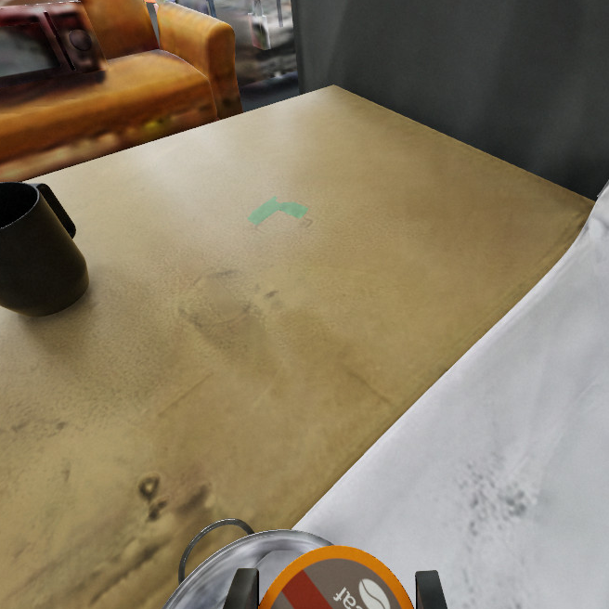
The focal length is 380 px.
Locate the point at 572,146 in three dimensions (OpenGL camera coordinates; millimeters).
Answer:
(362, 213, -452)

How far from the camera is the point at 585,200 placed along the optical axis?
0.447m

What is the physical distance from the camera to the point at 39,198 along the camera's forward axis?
347 mm

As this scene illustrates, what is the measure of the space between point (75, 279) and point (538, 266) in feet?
1.555

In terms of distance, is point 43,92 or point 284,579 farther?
point 43,92

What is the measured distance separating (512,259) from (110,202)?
1.668 ft

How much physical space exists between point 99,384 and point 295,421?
170mm

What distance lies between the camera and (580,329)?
32.6 cm

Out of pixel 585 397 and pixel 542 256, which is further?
pixel 542 256

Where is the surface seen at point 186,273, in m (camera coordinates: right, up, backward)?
(-0.123, 0.036, -0.424)

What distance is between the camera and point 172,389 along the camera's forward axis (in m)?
0.336

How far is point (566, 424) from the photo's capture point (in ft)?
0.904

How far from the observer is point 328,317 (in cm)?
36.7

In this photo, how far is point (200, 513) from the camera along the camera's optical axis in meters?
0.273

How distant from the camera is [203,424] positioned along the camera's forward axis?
31.3cm

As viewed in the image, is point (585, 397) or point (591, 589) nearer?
point (591, 589)

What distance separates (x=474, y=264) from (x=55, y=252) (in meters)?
0.409
